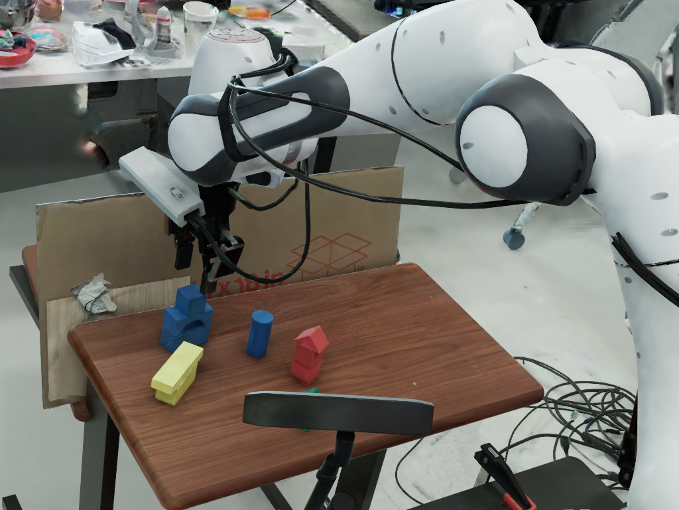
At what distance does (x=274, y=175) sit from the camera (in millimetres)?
1258

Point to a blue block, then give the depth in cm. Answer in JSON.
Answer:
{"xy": [175, 323], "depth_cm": 138.3}

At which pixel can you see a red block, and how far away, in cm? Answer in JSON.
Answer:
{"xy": [310, 340], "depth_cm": 137.4}

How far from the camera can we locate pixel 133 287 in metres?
1.478

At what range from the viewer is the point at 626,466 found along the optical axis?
140.5 cm

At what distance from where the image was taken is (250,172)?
3.764 feet

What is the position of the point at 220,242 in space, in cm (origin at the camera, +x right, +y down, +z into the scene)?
(-14.8, -1.6, 129.5)

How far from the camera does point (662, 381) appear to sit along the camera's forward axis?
0.840 m

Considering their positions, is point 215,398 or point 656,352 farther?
point 215,398

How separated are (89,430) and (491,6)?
90.3 cm

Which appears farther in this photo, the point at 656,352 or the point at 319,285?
the point at 319,285

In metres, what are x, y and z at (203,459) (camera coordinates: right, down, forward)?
(-0.164, 0.247, 1.259)

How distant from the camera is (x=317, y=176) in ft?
5.217

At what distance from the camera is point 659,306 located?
2.727 feet

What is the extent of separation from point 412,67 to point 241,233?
65.7 centimetres

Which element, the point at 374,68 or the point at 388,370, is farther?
the point at 388,370

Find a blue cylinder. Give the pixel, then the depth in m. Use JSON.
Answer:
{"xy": [258, 346], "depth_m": 1.427}

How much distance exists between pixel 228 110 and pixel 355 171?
0.580 m

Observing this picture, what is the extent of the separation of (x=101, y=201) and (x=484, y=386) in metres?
0.596

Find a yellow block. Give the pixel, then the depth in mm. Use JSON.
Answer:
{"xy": [169, 370], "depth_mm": 1313}

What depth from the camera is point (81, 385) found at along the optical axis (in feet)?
4.868
